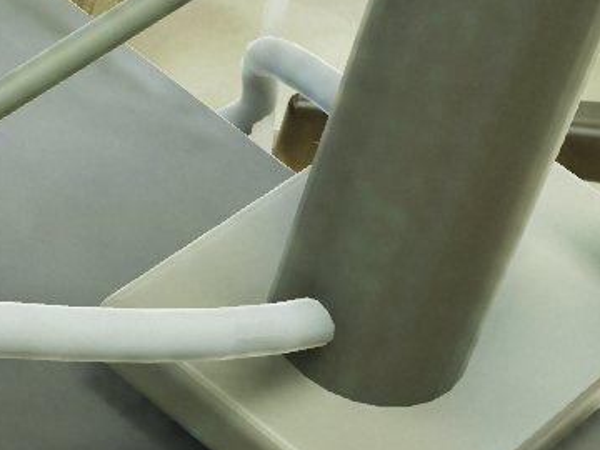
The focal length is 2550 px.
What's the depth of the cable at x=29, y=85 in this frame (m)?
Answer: about 0.323m
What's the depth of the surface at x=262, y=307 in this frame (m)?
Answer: about 0.356m
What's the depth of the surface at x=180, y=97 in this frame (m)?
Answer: about 0.440m
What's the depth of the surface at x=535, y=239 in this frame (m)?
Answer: about 0.410m
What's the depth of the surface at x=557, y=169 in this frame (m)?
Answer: about 0.424m
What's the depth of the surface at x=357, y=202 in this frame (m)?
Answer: about 0.352m
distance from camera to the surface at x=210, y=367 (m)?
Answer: about 0.371m
